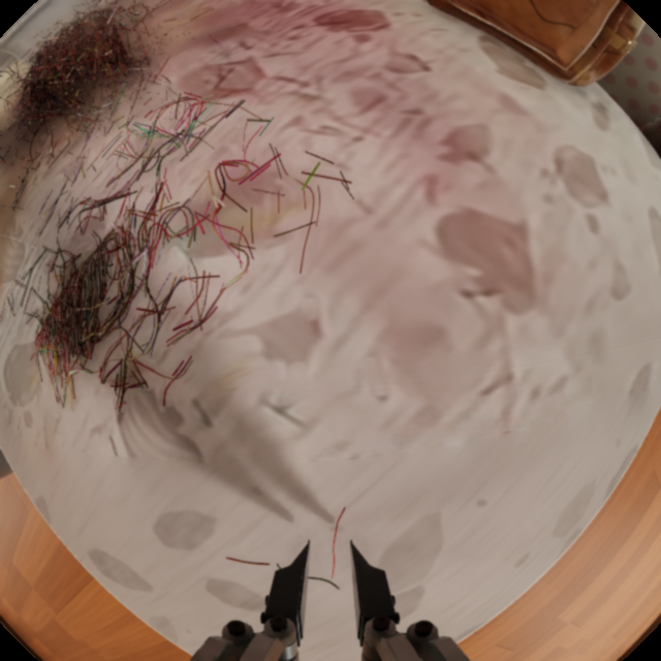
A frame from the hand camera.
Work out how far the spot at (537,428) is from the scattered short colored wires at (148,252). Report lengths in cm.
The real-world distance between the spot at (537,428) and the scattered short colored wires at (148,252) is approximately 23.9 centimetres.

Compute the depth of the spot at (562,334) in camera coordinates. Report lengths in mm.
The spot at (562,334) sits 141 millimetres from the camera.

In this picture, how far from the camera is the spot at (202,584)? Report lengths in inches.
The spot at (202,584) lies at roughly 5.3 inches from the camera.

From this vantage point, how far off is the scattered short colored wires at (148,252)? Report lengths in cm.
The scattered short colored wires at (148,252) sits 14.3 centimetres from the camera.

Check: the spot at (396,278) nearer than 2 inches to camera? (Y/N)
N

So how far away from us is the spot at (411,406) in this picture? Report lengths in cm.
The spot at (411,406) is at a depth of 14.0 centimetres.

